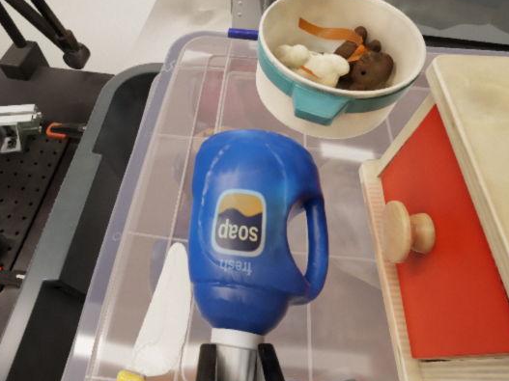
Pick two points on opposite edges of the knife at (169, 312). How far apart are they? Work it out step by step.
Actual size ≈ 2.4 cm
Edge pixels: (149, 305), (188, 319)
Size in pixels = √((188 − 149)² + (319 − 305)²) = 41 px
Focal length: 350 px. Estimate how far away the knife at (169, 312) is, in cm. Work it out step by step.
Distance = focal length × actual size ÷ size in pixels = 350 × 2.4 ÷ 41 = 20.5 cm
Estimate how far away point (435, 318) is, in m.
0.171
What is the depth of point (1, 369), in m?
0.257
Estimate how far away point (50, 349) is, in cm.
30.9
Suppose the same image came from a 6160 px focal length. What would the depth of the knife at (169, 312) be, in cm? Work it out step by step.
Distance = focal length × actual size ÷ size in pixels = 6160 × 2.4 ÷ 41 = 360.6 cm
